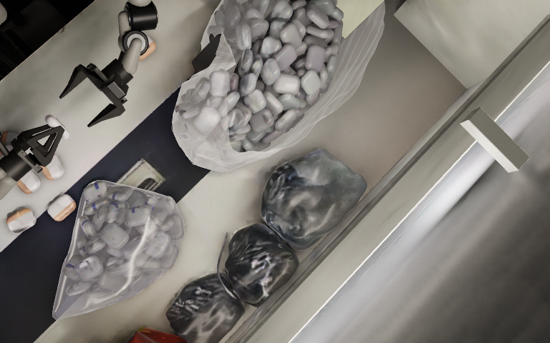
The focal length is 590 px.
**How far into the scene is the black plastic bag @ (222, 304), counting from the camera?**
1.32 m.

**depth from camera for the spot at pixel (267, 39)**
1.31 m.

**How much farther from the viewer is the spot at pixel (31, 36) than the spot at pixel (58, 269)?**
0.60 m.

